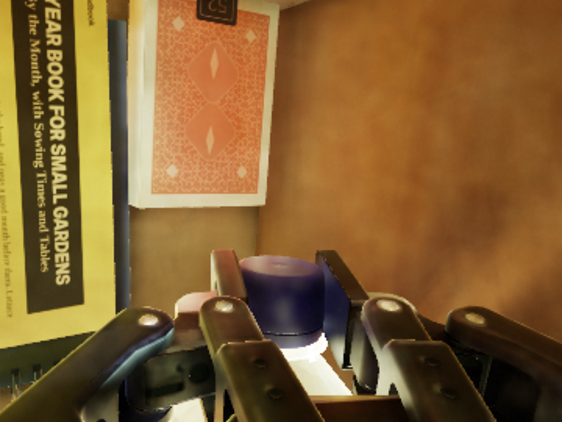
- distance between the surface at column 503, row 143 and the surface at column 387, row 38: 2.5 inches
- the surface at column 174, row 354 depth: 4.4 inches
- the surface at column 298, row 386 depth (from camera): 3.5 inches
- range the surface at column 298, row 386 to the surface at column 455, row 230: 4.1 inches
- sensor-to-surface at column 67, row 235 distance: 6.8 inches
- depth to the surface at column 455, row 230: 7.0 inches
- distance between the surface at column 330, row 166 and the surface at column 174, row 354: 5.2 inches
- farther from camera (the surface at column 387, row 38 vs the surface at column 503, row 143): the surface at column 387, row 38
